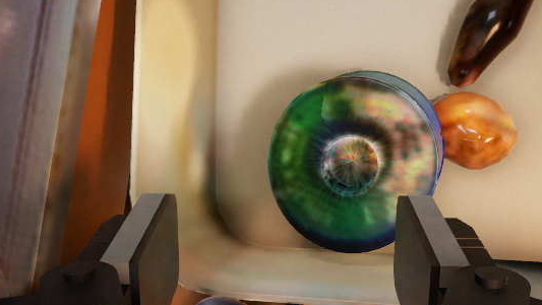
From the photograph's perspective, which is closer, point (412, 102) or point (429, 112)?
point (412, 102)

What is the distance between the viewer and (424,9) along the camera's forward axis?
23.6cm

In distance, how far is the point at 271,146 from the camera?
215mm

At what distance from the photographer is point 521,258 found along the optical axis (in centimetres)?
22.6

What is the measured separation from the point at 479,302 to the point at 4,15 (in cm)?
14.6

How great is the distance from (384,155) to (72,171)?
0.087m

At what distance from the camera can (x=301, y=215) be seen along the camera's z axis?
8.39 inches

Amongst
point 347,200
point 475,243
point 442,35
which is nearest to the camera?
point 475,243

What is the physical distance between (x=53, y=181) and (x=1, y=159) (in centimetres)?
1.5

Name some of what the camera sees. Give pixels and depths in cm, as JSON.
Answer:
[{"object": "iridescent green disc", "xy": [380, 140], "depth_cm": 20.4}, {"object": "dark brown spindle", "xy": [473, 48], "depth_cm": 21.8}]

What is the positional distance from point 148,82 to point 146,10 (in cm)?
2.0

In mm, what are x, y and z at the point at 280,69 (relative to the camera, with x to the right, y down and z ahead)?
(3, -28, 245)

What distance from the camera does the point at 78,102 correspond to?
0.197 metres

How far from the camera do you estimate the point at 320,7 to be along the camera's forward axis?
9.57 inches

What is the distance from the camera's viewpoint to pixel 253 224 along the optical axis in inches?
9.62

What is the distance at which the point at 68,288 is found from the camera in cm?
11.1

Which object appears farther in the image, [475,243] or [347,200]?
[347,200]

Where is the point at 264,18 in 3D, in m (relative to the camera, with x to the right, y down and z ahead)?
(-0.002, -0.046, 0.247)
